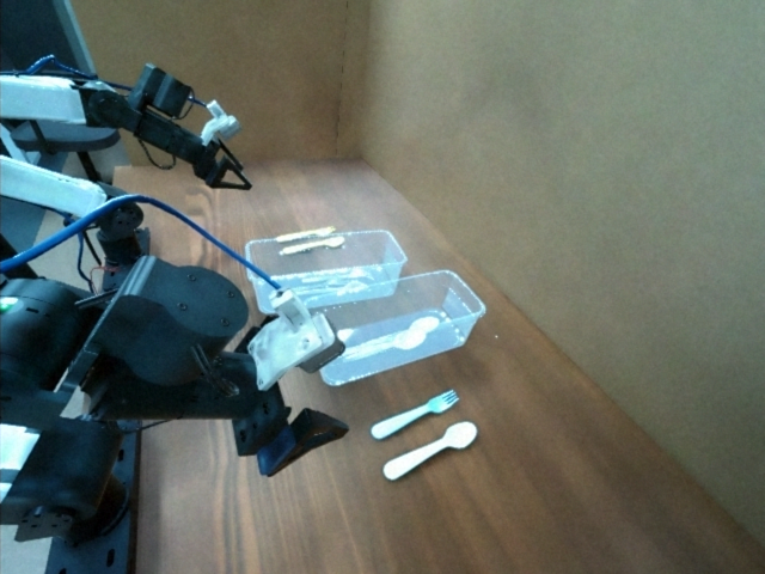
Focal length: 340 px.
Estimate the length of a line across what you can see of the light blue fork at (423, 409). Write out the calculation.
True span ≈ 15.7 cm
Opposite edges: (371, 433), (456, 396)
Span in the image = √((456 − 371)² + (433 − 396)²) = 93 px
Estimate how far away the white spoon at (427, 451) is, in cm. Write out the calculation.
True span ≈ 15.9 cm
Opposite edges: (385, 473), (475, 427)
Span in the image = √((475 − 385)² + (473 − 427)²) = 101 px
Distance from the camera = focal length × true span / span in the image = 340 × 15.9 / 101 = 53.5 cm
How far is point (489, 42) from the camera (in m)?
0.70
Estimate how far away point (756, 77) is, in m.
0.38
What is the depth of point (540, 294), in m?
0.71
